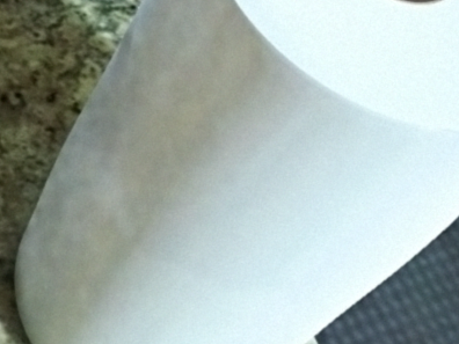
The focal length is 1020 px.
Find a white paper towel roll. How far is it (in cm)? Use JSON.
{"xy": [308, 133], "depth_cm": 31.1}
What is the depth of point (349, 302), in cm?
42.3
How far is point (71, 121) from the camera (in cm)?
60.6
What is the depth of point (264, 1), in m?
0.31
